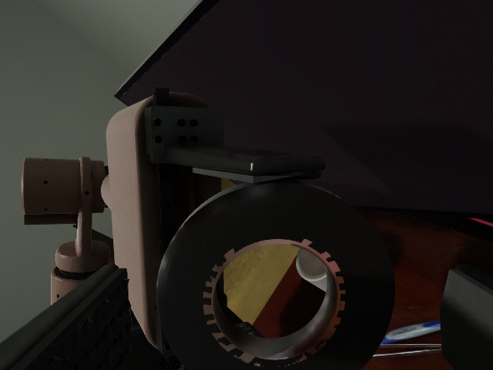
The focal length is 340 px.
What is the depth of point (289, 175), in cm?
9.3
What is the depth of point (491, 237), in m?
0.41
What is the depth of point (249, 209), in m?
0.09
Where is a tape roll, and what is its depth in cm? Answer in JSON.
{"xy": [204, 330], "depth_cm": 9.9}
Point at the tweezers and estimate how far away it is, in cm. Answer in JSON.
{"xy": [423, 352], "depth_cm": 38.3}
